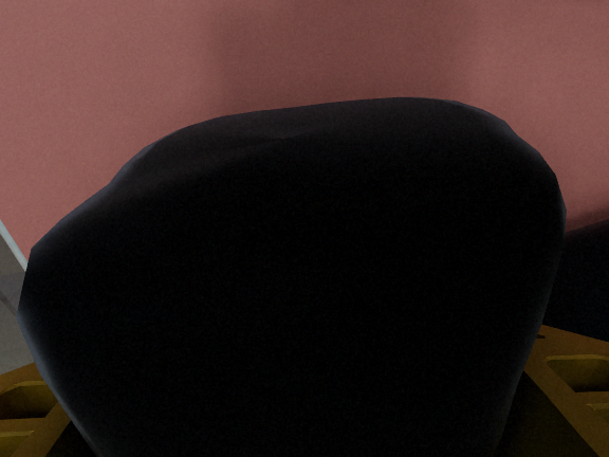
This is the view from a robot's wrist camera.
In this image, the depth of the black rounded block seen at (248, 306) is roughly 38 mm.
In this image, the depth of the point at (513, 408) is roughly 74 mm.
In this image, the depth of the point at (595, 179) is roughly 132 mm.
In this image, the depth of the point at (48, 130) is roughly 118 mm.
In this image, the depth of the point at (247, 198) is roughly 45 mm.
